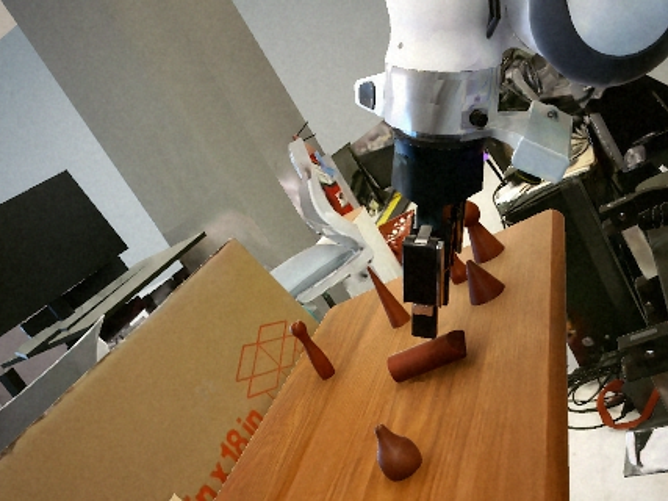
From where the picture was taken, the dark red large pawn at (482, 240) is about 83.8cm away.
From where the picture was taken, the spot at (129, 467) is about 66.6cm away.
From where the picture was taken, the dark red tall cylinder at (427, 359) is about 65.4cm away.
From where the picture was taken, the light grey chair at (330, 265) is about 256.6cm away.
